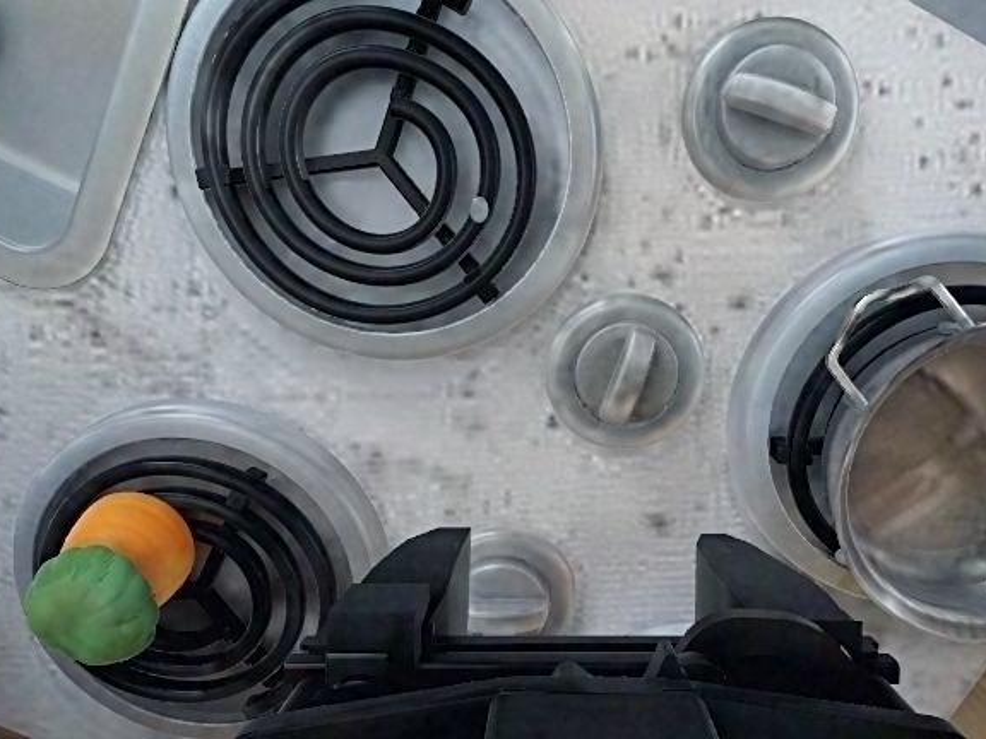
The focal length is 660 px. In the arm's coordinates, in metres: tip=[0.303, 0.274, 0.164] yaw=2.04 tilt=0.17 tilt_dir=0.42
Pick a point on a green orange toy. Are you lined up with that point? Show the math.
Green orange toy: pixel (93, 621)
Where the gripper would land: (572, 455)
Offset right in the picture ≈ -0.132 m
Offset up in the picture ≈ -0.024 m
Picture right, in the arm's axes = (cos(yaw), sin(yaw)) = (cos(2.04), sin(2.04)) = (-0.452, 0.892)
Picture up, in the arm's axes = (-sin(yaw), cos(yaw)) = (-0.892, -0.452)
Move = offset right × picture right + offset up × picture up = -0.132 × (-0.452, 0.892) + (-0.024) × (-0.892, -0.452) = (0.081, -0.107) m
Target = tip + move = (0.303, 0.274) + (0.081, -0.107) = (0.384, 0.167) m
Distance to move = √(0.081² + (-0.107)²) = 0.134 m
Lined up (within 0.02 m)? 0.134 ≥ 0.02, so no
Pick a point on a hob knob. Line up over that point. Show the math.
Hob knob: pixel (767, 117)
Where the gripper would land: (572, 455)
Offset right in the picture ≈ 0.057 m
Offset up in the picture ≈ 0.112 m
Picture right, in the arm's axes = (cos(yaw), sin(yaw)) = (cos(2.04), sin(2.04)) = (-0.452, 0.892)
Picture up, in the arm's axes = (-sin(yaw), cos(yaw)) = (-0.892, -0.452)
Move = offset right × picture right + offset up × picture up = 0.057 × (-0.452, 0.892) + 0.112 × (-0.892, -0.452) = (-0.126, 0.000) m
Target = tip + move = (0.303, 0.274) + (-0.126, 0.000) = (0.177, 0.274) m
Distance to move = √((-0.126)² + 0.000²) = 0.126 m
Lined up before the move (within 0.02 m)? 0.126 ≥ 0.02, so no
